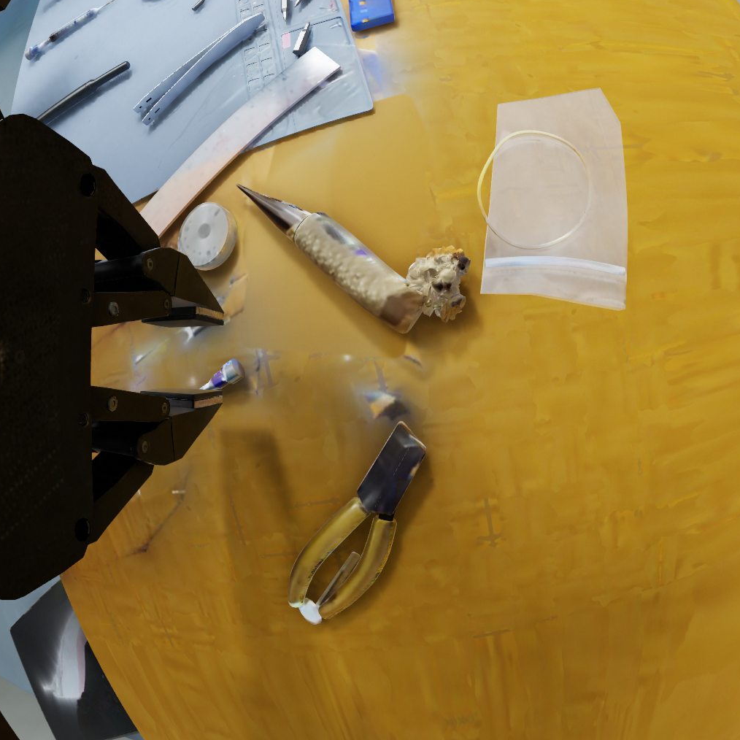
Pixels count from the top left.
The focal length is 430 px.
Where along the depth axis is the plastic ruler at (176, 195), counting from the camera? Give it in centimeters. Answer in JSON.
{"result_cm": 20.3}
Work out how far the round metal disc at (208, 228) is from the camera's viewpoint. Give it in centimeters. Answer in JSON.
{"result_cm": 19.6}
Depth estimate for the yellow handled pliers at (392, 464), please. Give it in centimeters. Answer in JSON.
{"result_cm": 18.4}
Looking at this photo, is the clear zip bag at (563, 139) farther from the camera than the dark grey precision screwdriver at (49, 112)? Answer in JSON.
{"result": false}
